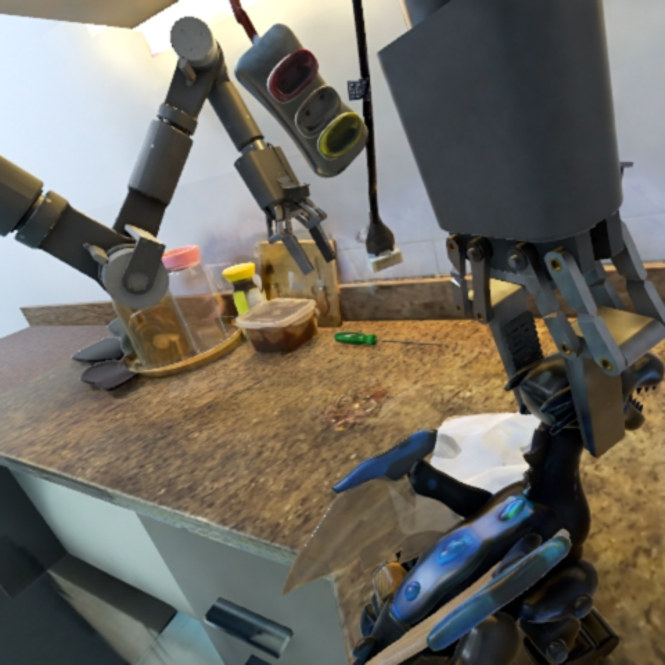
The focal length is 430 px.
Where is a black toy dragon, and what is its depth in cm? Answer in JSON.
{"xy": [431, 601], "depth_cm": 22.1}
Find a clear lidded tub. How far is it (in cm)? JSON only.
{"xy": [283, 345], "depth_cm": 79.1}
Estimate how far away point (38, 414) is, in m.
0.815
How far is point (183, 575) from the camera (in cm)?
69.5
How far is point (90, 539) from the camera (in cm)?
146.3
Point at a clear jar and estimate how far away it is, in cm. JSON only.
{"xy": [193, 311], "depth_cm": 84.2}
